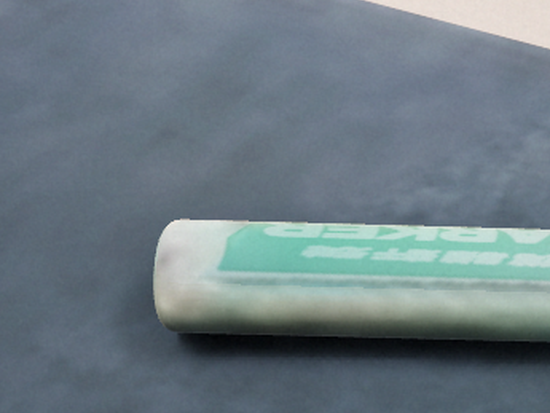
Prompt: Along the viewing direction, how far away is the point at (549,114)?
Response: Somewhere near 8.7 inches.

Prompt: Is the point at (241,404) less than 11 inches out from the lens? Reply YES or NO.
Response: YES.

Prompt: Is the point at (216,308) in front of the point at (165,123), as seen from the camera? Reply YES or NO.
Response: YES.

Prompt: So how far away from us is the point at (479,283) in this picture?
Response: Estimated at 6.7 inches.

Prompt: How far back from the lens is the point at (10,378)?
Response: 7.3 inches from the camera.

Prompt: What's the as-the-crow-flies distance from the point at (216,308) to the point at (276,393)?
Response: approx 0.6 inches

